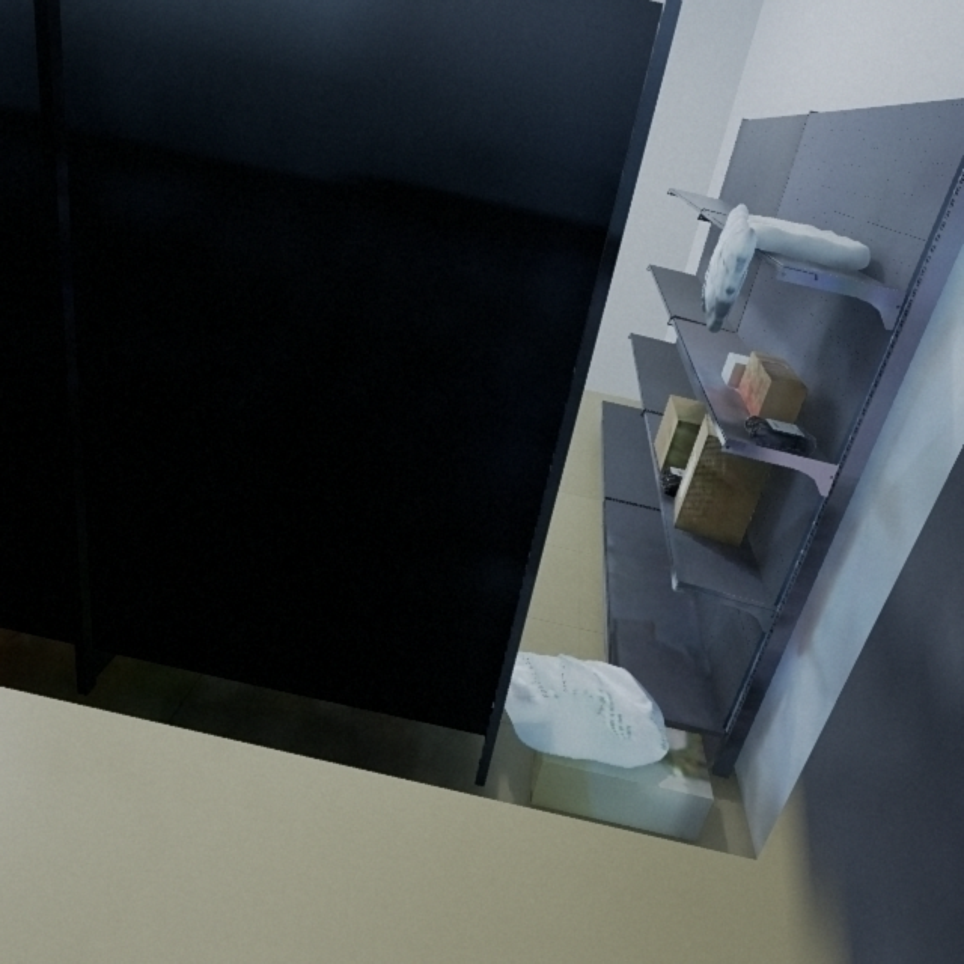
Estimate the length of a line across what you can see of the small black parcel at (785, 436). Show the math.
Real size: about 18.6 cm
Edge pixels: (744, 426), (816, 444)
Size in the image = sqrt((816 - 744)^2 + (444 - 426)^2) = 74 px
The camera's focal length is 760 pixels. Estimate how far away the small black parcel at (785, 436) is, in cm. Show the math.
Distance = focal length * real size / size in the image = 760 * 18.6 / 74 = 191.0 cm
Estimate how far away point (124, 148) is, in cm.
162.4
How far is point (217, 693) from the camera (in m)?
2.341
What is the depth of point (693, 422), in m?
2.793
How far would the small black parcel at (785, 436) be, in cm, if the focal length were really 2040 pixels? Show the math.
Distance = focal length * real size / size in the image = 2040 * 18.6 / 74 = 512.8 cm
